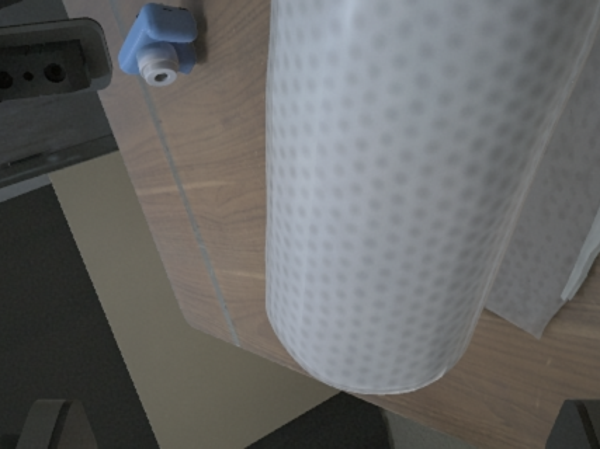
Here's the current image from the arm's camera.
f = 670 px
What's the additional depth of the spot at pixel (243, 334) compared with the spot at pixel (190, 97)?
Approximately 0.142 m.
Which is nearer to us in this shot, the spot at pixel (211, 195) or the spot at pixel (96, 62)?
The spot at pixel (96, 62) sits closer.
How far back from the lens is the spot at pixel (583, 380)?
Approximately 0.362 m.
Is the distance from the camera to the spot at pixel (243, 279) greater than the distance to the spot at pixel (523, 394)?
yes
